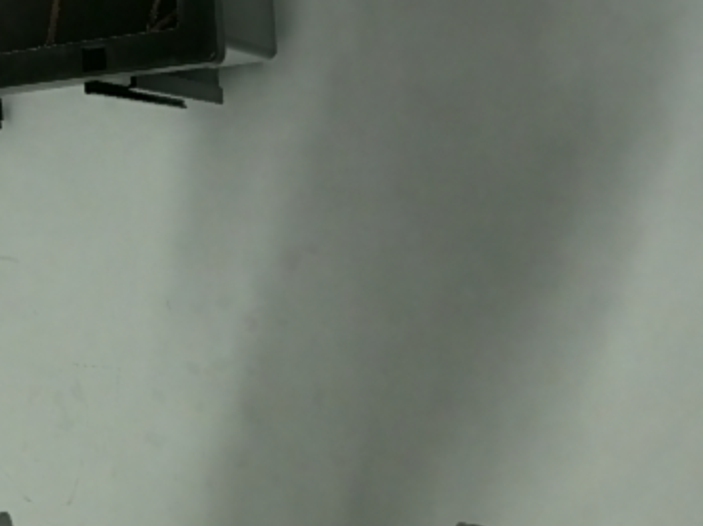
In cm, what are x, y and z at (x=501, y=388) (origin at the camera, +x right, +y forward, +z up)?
(4.5, 28.6, -3.9)

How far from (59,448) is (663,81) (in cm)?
24.4

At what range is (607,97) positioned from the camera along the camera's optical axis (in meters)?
0.271

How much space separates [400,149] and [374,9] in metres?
0.046

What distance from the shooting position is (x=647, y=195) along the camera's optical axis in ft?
0.892

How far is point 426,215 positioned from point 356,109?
41 millimetres

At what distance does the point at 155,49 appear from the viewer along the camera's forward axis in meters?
0.214

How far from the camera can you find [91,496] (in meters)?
0.324

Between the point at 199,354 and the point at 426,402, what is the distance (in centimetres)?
8.1

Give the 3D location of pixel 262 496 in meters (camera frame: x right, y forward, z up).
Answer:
(-0.033, 0.308, -0.083)

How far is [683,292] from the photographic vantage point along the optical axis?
27.2cm

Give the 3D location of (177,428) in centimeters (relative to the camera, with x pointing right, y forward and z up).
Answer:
(-6.4, 31.3, -6.1)

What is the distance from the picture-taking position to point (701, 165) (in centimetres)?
26.8

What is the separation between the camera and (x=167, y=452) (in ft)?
1.033

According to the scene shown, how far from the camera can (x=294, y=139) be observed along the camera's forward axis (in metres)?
0.293

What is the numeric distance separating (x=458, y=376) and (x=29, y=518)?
0.180 m

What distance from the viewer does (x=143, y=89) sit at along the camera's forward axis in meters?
0.229
